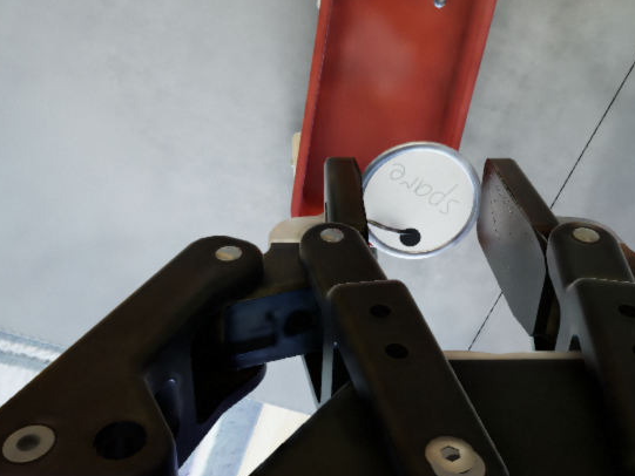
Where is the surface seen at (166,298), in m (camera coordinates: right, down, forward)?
(-0.023, 0.009, 0.107)

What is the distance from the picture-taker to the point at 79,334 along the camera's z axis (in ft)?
0.995

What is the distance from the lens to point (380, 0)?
0.701 ft

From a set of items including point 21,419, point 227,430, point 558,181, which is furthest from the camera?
point 227,430

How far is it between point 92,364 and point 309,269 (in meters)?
0.040

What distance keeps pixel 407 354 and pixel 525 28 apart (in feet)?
0.613

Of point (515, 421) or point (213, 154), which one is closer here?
point (515, 421)

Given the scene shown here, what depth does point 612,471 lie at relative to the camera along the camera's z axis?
0.081m

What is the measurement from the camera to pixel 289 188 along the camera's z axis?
27.1cm

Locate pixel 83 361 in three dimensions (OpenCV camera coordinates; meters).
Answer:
(-0.031, 0.016, 0.094)

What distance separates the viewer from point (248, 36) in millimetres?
244

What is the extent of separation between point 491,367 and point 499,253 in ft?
0.203

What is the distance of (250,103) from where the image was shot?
25.5cm

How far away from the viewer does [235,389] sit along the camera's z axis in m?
0.123

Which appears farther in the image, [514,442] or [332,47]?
[332,47]

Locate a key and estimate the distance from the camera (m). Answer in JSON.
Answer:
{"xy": [403, 213], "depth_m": 0.172}

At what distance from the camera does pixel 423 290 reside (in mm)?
294

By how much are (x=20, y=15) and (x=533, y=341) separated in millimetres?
202
